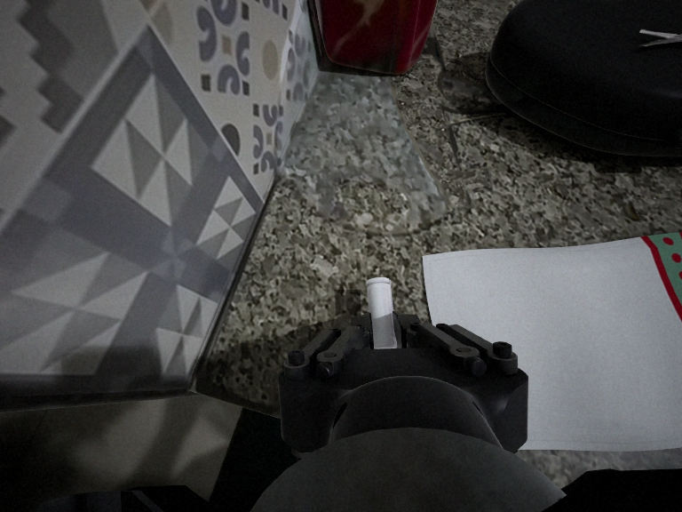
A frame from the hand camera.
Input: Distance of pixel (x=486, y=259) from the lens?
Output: 26.6 centimetres.
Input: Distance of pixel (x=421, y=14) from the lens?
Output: 30.4 centimetres.
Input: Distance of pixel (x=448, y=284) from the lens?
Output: 26.3 centimetres.
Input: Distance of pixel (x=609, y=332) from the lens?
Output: 23.2 centimetres.
